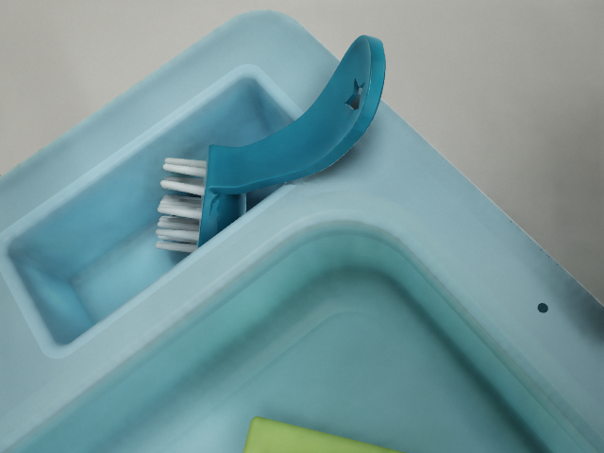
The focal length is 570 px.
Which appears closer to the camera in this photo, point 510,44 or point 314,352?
point 314,352

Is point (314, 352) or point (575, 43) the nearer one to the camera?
point (314, 352)

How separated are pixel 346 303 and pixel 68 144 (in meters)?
0.107

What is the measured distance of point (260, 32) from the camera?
0.186 metres

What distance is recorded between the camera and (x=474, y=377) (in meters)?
0.182

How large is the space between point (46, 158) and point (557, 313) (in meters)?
0.153

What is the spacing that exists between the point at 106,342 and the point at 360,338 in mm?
87

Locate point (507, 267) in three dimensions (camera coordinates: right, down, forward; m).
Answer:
(0.051, 0.010, 0.143)

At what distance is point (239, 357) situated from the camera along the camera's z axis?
0.654ft

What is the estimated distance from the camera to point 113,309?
194 mm

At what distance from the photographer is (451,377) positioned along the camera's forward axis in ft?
0.615

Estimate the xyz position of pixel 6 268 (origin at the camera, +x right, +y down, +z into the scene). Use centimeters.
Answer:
(-8.5, 1.2, 16.5)

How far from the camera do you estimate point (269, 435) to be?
140mm

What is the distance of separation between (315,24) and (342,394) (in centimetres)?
20.0

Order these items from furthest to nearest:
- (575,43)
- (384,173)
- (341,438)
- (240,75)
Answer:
(575,43), (240,75), (384,173), (341,438)

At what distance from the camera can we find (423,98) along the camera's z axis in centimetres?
27.8

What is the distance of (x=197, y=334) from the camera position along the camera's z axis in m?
0.170
